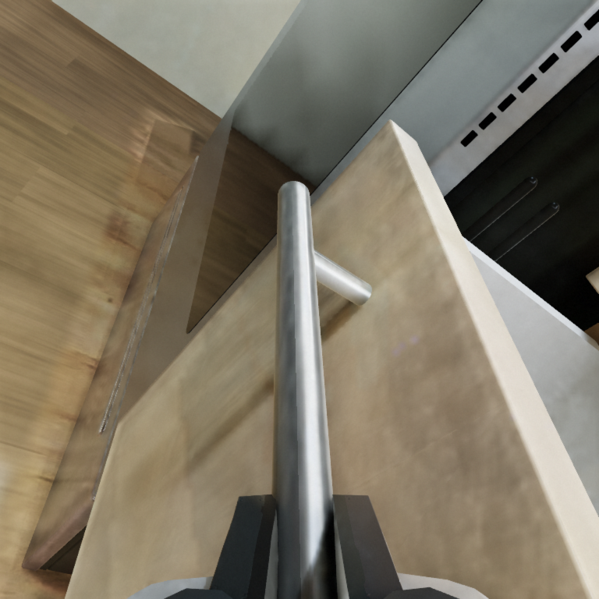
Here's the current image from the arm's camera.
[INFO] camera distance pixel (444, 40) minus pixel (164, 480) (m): 0.048
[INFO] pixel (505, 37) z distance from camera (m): 0.229
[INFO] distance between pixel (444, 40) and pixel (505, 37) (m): 0.061
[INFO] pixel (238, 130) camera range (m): 0.735
